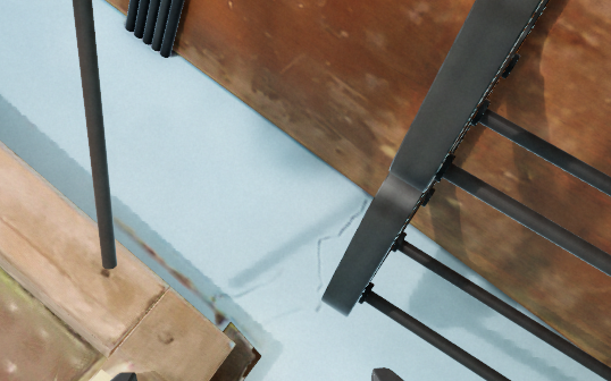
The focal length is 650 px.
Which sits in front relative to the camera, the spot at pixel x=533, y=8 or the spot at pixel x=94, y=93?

The spot at pixel x=533, y=8

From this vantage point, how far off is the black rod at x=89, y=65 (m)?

0.344 m

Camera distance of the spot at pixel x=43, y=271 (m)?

0.457 m

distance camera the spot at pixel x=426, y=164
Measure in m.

0.327 m

